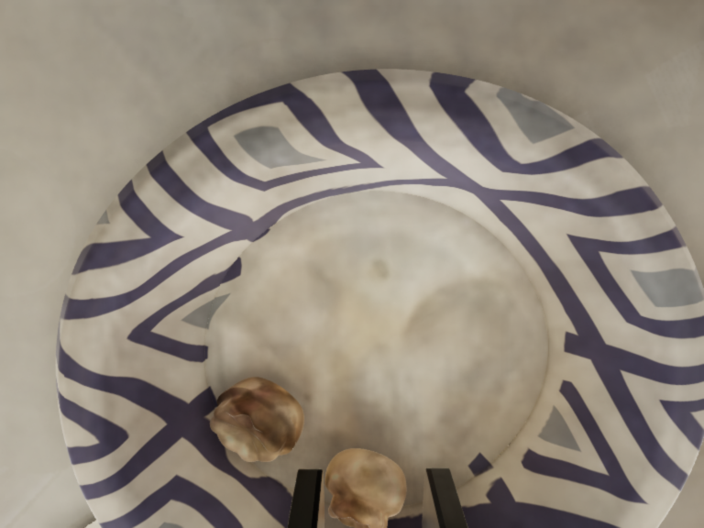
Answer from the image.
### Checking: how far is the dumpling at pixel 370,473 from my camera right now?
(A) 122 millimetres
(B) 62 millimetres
A

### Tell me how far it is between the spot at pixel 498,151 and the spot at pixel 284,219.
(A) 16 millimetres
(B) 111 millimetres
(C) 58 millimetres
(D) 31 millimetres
C

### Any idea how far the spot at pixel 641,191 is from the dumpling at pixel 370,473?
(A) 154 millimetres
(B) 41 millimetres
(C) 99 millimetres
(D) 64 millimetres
C

